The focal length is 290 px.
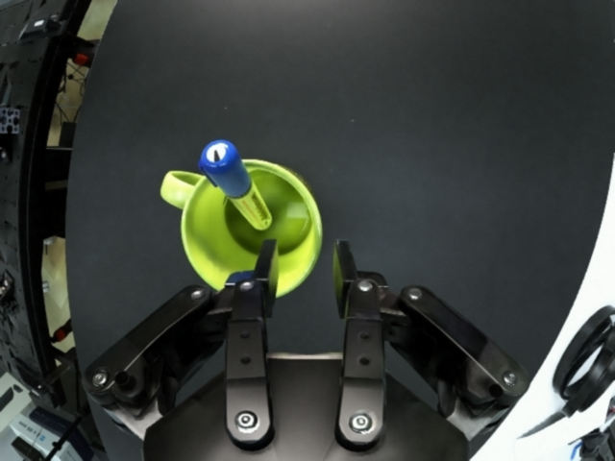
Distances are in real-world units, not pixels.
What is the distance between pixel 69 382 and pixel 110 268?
157.0 centimetres

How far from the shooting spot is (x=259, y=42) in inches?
8.81

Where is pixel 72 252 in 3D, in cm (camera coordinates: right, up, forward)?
(-29.0, -2.7, 26.9)

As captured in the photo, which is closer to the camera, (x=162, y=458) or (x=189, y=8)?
(x=162, y=458)

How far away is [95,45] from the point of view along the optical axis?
0.236 m

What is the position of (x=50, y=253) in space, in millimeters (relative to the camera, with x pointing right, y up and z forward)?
(-1330, -117, 1055)

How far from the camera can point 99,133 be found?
0.241 m

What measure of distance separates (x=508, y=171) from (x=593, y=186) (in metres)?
0.173

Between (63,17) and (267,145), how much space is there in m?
0.311

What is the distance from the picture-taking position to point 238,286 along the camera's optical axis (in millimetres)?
105

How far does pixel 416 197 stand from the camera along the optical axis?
9.95 inches

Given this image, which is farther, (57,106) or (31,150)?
(57,106)

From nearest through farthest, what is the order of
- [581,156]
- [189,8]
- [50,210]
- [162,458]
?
[162,458] → [189,8] → [581,156] → [50,210]

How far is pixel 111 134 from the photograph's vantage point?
24.1 centimetres

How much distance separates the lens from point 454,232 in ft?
0.851

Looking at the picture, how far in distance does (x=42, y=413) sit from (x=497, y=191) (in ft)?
6.462

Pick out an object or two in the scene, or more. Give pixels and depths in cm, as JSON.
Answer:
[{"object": "black strap roll", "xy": [597, 324], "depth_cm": 29.1}, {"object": "whiteboard marker", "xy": [252, 196], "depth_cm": 16.5}]

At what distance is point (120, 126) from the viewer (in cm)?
23.9
